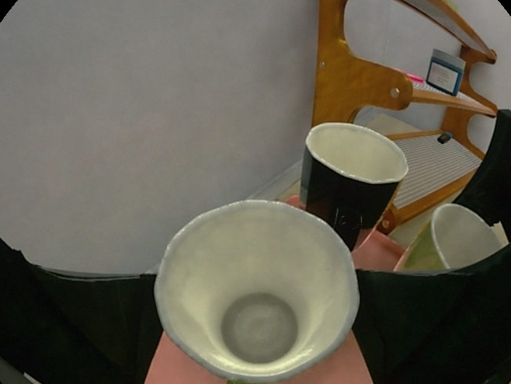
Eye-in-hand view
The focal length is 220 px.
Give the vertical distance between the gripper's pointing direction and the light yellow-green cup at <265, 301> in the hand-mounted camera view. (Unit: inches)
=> down by 3 inches
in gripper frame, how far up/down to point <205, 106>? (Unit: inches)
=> up by 3 inches
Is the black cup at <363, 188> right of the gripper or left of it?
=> right
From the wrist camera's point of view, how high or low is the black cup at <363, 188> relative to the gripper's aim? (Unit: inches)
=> up by 1 inch
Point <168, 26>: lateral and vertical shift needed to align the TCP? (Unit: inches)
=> left by 3 inches, up by 6 inches
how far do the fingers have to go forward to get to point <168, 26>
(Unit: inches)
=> 3 inches
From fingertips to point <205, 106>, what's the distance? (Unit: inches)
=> 6 inches
